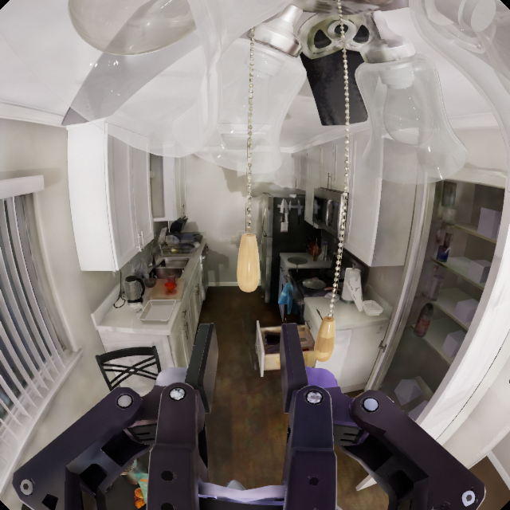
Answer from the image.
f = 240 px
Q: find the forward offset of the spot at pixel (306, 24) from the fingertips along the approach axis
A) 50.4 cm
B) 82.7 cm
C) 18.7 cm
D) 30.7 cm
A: C
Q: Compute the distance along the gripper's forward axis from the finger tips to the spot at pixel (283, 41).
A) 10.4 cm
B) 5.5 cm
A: A
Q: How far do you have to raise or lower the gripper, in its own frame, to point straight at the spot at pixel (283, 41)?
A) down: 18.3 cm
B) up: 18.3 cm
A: B
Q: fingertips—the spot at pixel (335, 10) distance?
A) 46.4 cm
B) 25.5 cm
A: B
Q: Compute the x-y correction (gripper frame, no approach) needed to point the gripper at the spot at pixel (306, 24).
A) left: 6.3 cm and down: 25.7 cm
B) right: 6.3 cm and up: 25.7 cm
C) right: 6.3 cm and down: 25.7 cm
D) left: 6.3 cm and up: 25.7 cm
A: B
